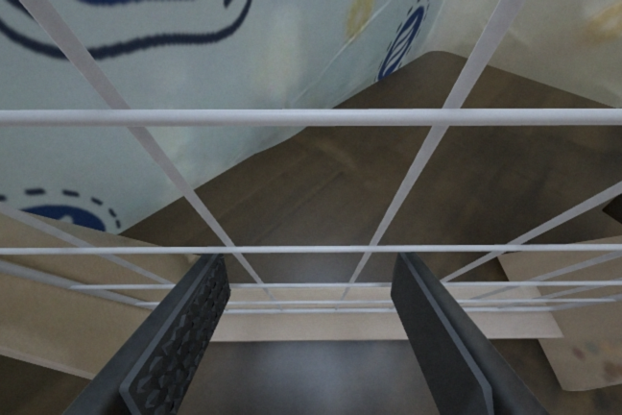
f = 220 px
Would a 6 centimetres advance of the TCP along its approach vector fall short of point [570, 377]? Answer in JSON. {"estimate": false}
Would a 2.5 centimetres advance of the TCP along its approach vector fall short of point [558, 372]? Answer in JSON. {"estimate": true}
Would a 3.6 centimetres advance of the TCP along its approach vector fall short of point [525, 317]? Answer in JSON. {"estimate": true}
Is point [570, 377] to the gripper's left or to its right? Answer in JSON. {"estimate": "right"}
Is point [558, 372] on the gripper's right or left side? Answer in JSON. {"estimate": "right"}
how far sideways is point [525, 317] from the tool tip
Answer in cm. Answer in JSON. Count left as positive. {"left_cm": -19}
